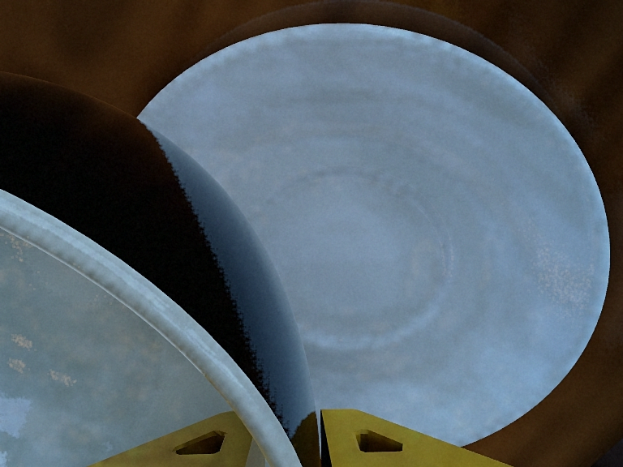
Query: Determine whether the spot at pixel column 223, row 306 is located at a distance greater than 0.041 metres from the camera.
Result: yes
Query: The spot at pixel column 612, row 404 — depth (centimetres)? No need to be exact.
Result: ~21 centimetres
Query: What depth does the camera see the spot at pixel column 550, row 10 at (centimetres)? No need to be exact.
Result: ~16 centimetres
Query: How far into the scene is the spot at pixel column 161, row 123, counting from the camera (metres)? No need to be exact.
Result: ~0.17 metres
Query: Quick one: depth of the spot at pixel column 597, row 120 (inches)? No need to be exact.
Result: ~7 inches
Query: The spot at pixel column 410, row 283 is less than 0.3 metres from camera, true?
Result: yes
